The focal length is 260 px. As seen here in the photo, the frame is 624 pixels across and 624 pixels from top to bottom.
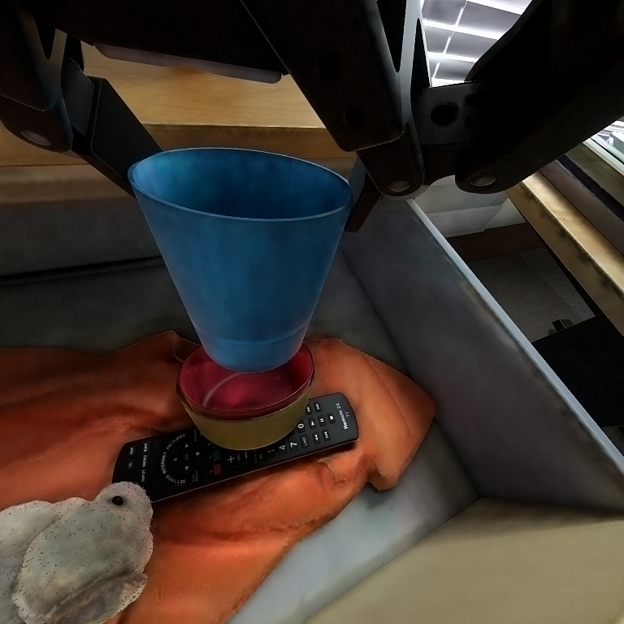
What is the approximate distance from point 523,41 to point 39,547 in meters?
0.277

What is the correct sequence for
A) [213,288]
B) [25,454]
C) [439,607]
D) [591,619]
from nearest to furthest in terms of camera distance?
[213,288] < [591,619] < [439,607] < [25,454]

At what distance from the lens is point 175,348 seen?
29.1cm

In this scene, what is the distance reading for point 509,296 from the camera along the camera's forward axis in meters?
1.246

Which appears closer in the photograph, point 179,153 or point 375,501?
point 179,153

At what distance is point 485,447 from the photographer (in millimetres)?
269

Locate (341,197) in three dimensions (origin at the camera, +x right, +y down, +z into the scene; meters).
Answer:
(0.012, -0.047, 0.108)

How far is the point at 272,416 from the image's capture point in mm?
195

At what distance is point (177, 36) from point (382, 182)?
0.153 feet

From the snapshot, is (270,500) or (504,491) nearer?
(270,500)

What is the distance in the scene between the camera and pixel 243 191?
0.131m

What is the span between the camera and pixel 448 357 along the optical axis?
286mm

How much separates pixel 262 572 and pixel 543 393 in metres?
0.269

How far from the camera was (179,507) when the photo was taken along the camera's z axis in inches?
8.44

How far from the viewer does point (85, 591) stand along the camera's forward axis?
0.442 ft

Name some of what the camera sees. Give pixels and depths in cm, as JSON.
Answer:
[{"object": "bowl", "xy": [271, 423], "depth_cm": 20.0}]

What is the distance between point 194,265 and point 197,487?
0.700 feet

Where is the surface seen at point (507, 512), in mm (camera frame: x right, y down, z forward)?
(180, 184, 241)
